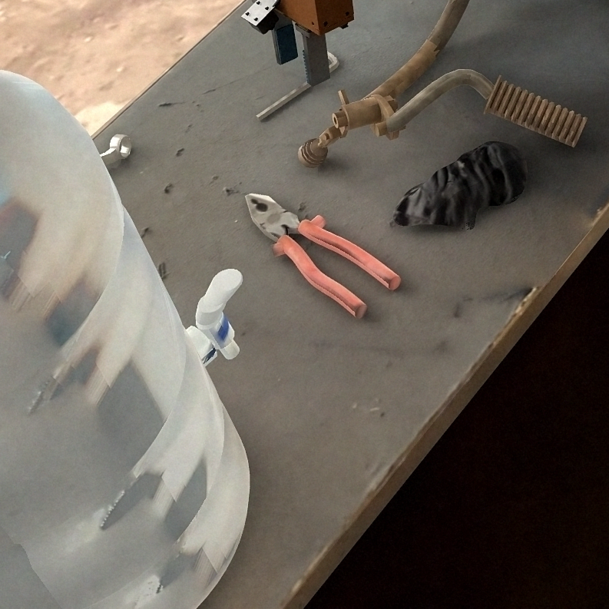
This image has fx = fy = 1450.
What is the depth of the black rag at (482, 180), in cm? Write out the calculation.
True size ≈ 12.4 cm
Edge pixels: (416, 224), (523, 154)
Size in the image = √((523 - 416)² + (224 - 154)²) = 128 px
Depth = focal length · true size / size in the image = 1450 · 12.4 / 128 = 140.5 cm
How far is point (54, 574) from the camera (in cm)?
99.5
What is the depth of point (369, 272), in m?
1.32
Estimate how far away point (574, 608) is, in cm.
167.2
